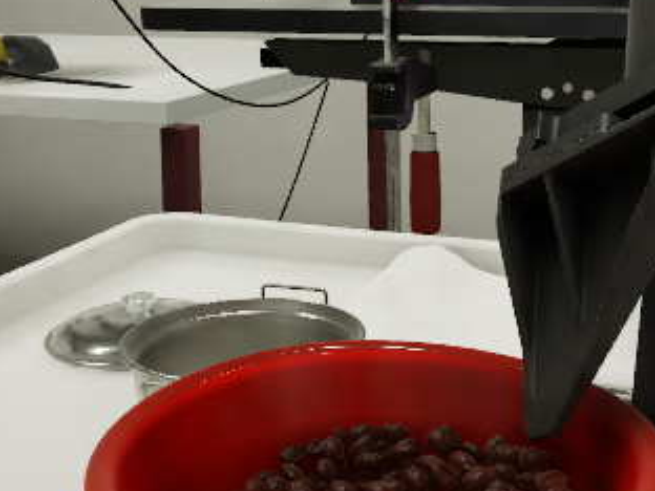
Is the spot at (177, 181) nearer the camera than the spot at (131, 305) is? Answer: no
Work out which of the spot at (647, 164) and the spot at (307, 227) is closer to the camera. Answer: the spot at (647, 164)
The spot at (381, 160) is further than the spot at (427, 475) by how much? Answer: 179.7 centimetres
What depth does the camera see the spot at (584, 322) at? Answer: 34.7 centimetres
